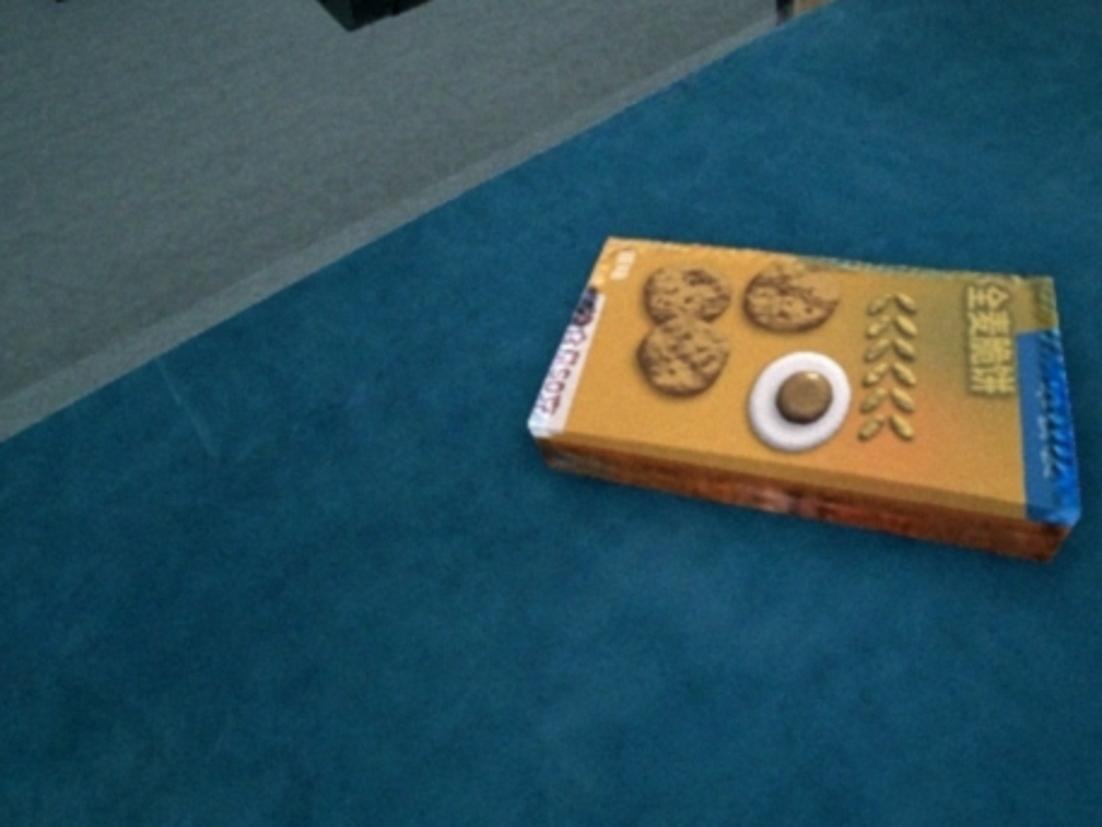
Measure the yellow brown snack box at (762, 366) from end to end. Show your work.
True span ≈ 14.9 cm
Edges: (566, 330), (1072, 425)
Span in pixels = √((1072 − 566)² + (425 − 330)²) = 515 px
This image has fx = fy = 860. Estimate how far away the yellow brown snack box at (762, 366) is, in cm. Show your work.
Depth = focal length × true span / span in pixels = 860 × 14.9 / 515 = 24.9 cm
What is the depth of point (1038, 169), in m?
0.33
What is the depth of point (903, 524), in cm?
23.3
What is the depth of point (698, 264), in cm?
28.6
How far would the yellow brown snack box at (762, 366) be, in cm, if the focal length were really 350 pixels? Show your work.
Depth = focal length × true span / span in pixels = 350 × 14.9 / 515 = 10.1 cm
